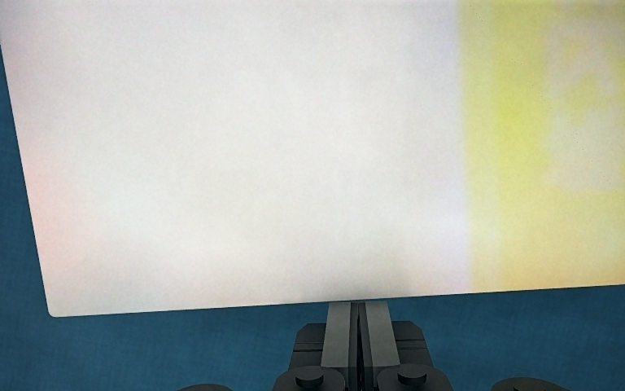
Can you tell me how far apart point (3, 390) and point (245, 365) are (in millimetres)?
95

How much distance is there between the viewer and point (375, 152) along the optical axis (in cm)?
14.7

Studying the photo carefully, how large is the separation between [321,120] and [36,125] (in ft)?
0.210

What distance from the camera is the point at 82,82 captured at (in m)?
0.144

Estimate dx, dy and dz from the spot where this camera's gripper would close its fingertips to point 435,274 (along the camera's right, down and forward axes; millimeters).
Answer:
(18, -18, 1)

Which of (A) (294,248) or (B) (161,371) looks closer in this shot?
(A) (294,248)

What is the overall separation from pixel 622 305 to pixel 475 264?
134 mm

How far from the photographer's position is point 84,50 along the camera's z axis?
0.471 ft

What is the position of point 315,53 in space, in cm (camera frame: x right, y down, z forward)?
(0.1, -3.1, 14.4)

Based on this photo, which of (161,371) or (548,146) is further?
(161,371)

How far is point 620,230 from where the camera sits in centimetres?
15.0

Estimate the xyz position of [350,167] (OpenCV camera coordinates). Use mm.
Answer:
(9, -6, 147)

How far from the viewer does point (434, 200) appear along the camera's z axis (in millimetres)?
149

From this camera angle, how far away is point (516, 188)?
14.8 centimetres

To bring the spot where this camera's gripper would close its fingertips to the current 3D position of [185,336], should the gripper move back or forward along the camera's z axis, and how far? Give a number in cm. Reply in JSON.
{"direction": "forward", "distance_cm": 10.2}

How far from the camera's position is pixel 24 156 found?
0.147m

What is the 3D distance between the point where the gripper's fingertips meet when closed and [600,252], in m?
0.060

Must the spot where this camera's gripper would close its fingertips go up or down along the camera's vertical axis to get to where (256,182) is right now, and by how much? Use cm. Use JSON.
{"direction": "up", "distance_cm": 3.9}

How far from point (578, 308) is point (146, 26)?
19.5cm

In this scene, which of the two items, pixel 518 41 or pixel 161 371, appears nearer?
pixel 518 41

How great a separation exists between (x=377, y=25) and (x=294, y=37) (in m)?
0.018

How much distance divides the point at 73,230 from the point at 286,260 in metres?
0.049

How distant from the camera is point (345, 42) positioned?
14.3 centimetres

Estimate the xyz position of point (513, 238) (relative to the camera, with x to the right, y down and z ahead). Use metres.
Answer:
(0.046, 0.010, 0.150)

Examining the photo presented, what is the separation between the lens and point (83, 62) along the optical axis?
0.472ft
